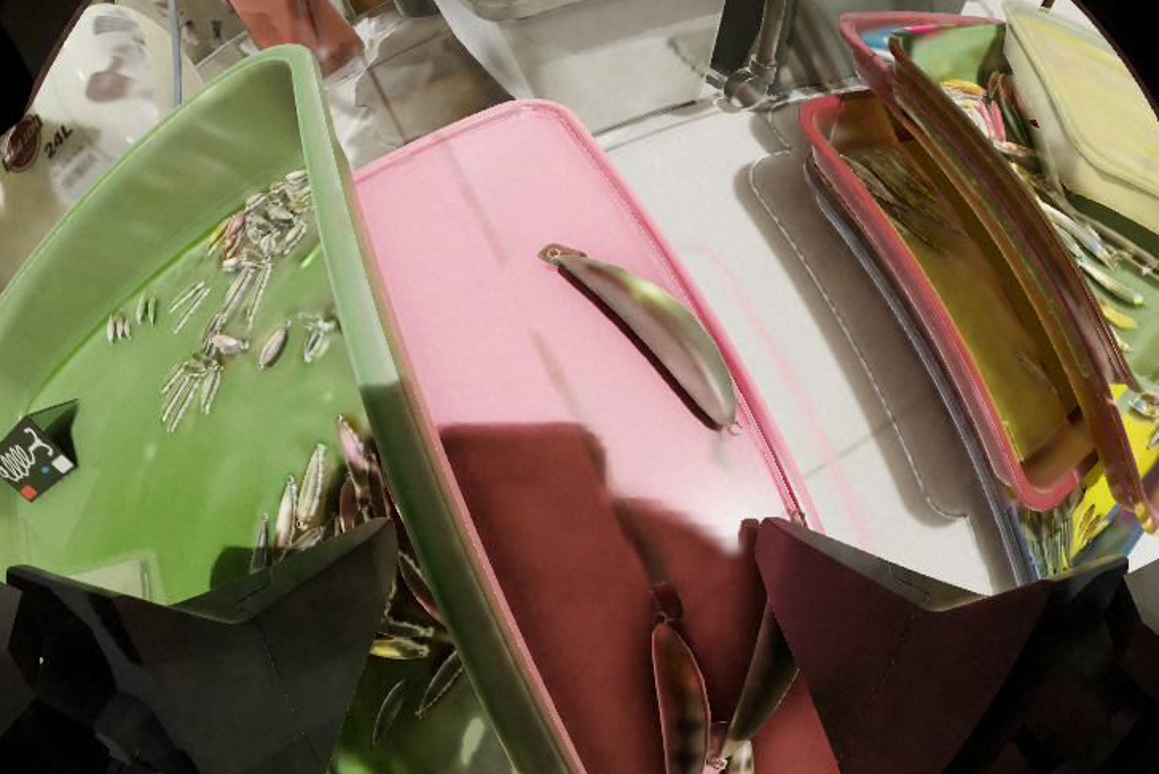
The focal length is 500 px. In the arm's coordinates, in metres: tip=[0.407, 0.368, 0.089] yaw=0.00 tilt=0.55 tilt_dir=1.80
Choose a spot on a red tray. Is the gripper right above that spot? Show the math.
Red tray: pixel (1102, 417)
Where the gripper would land: (584, 543)
Offset right in the image ≈ 0.316 m
Offset up in the image ≈ 0.048 m
Image right, in the arm's axes = (cos(yaw), sin(yaw)) = (cos(0.00), sin(0.00)) = (1.000, 0.000)
Image up, in the arm's axes = (-sin(yaw), cos(yaw)) = (0.000, 1.000)
Move = offset right × image right + offset up × image up = 0.316 × (1.000, 0.000) + 0.048 × (0.000, 1.000) = (0.316, 0.048) m
Target = tip + move = (0.407, 0.368) + (0.316, 0.048) = (0.723, 0.416) m
Distance to move = √(0.316² + 0.048²) = 0.320 m
Lined up (within 0.02 m)? 0.320 ≥ 0.02, so no
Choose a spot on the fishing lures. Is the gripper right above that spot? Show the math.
Fishing lures: pixel (982, 115)
Where the gripper would land: (584, 543)
Offset right in the image ≈ 0.299 m
Offset up in the image ≈ 0.273 m
Image right, in the arm's axes = (cos(yaw), sin(yaw)) = (cos(0.00), sin(0.00)) = (1.000, 0.000)
Image up, in the arm's axes = (-sin(yaw), cos(yaw)) = (0.000, 1.000)
Move = offset right × image right + offset up × image up = 0.299 × (1.000, 0.000) + 0.273 × (0.000, 1.000) = (0.299, 0.273) m
Target = tip + move = (0.407, 0.368) + (0.299, 0.273) = (0.706, 0.641) m
Distance to move = √(0.299² + 0.273²) = 0.405 m
Lined up (within 0.02 m)? 0.405 ≥ 0.02, so no
